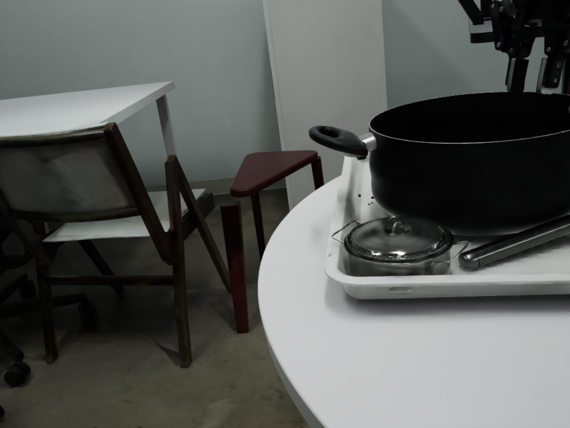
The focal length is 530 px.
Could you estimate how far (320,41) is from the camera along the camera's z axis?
6.819ft

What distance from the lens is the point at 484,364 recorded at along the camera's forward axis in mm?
370

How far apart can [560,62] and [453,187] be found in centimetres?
18.8

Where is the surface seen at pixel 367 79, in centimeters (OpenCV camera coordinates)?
(33.0, -53.7, 212.6)

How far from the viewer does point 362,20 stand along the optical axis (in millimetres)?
2047

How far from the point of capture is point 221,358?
5.212ft

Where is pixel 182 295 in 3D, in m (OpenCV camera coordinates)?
(-0.295, 0.236, 1.540)

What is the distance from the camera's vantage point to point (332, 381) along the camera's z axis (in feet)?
1.224

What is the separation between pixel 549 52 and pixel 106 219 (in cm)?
112.6

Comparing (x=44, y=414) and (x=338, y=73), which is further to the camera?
(x=338, y=73)

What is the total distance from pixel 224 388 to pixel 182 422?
15.0 cm

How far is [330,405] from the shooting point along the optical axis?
35.1cm

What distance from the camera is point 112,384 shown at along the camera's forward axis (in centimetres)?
153.3

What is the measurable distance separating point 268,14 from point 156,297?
3.804 ft

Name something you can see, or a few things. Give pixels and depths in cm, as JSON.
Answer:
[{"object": "desk chair", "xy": [26, 307], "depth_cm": 180.7}, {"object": "metal cookware", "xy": [405, 242], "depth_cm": 45.6}, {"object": "red stool", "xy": [253, 180], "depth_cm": 168.8}]

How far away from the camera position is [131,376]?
1.557 meters

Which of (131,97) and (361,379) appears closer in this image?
(361,379)

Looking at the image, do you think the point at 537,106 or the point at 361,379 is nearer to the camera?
the point at 361,379
